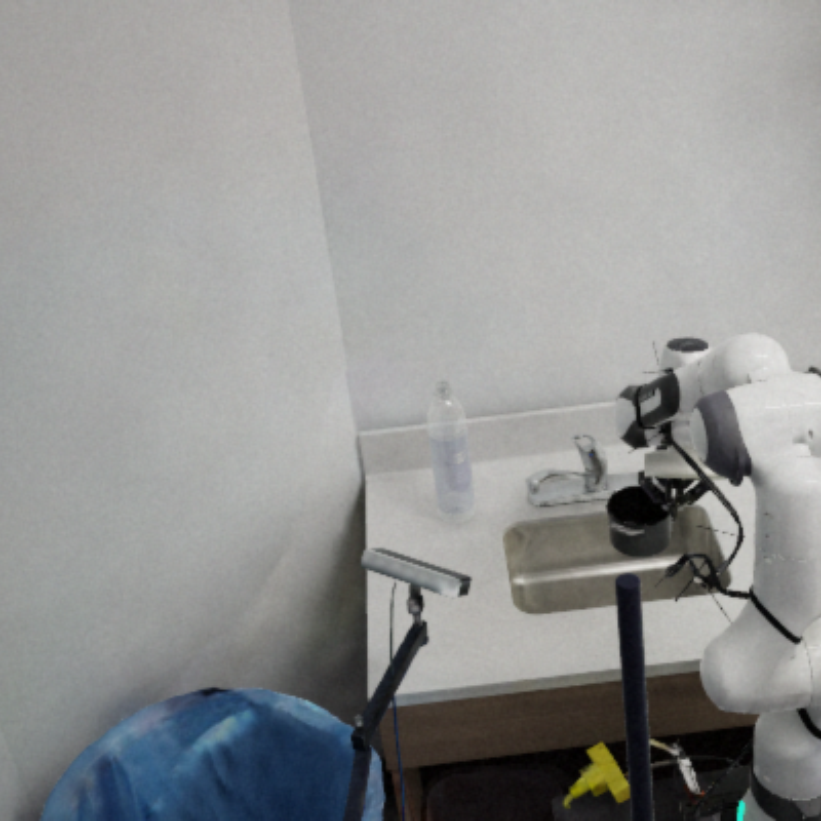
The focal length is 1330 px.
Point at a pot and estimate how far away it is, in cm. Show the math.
Pixel: (637, 534)
Opposite edges: (607, 522), (671, 522)
Apparent span = 671 − 607 = 64 px
Actual span ≈ 10.8 cm
Depth = focal length × actual span ÷ apparent span = 1330 × 10.8 ÷ 64 = 224.4 cm
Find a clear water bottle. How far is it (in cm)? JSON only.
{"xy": [454, 495], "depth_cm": 246.7}
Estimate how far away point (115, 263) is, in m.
2.07
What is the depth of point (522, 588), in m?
2.56
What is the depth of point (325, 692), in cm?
279.5
